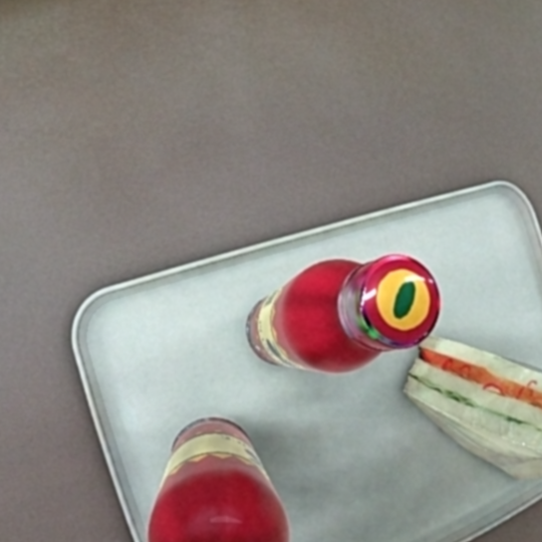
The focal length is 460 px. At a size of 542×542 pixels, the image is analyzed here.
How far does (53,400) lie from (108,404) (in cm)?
4.0

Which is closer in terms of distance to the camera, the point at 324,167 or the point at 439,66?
the point at 324,167

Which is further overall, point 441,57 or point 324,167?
point 441,57

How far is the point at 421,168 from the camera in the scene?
359 mm

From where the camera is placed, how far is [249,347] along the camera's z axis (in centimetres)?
30.8

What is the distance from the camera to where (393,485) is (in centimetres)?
30.9

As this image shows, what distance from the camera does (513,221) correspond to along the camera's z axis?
36.4 centimetres

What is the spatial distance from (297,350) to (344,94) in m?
0.253

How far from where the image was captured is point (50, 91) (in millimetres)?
319

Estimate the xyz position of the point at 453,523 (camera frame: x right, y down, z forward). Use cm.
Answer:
(15.1, 19.5, 31.2)

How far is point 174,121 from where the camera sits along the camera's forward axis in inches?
13.02

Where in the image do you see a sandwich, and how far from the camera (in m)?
[526,428], 0.252 m

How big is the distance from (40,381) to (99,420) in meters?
0.053

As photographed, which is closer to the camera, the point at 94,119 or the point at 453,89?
the point at 94,119

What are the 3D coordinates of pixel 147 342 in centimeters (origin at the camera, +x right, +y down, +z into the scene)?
(-8.1, 4.7, 29.7)

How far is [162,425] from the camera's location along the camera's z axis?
0.289 m

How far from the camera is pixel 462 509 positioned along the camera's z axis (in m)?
0.315

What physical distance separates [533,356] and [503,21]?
1.137 ft
